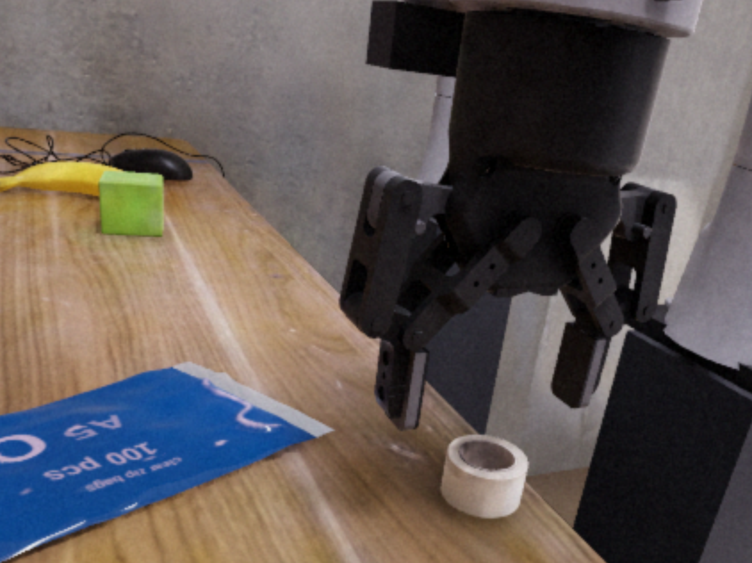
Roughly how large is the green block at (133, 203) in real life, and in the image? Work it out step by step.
Real size ≈ 5.7 cm
Edge pixels: (100, 203), (163, 203)
Size in pixels = 163 - 100 = 63 px
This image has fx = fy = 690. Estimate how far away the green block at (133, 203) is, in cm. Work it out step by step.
Depth = focal length · real size / size in pixels = 690 · 5.7 / 63 = 62.4 cm
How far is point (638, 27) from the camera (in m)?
0.23
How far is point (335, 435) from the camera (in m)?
0.38
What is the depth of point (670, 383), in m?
0.57
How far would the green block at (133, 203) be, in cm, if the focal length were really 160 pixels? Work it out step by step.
Depth = focal length · real size / size in pixels = 160 · 5.7 / 63 = 14.5 cm
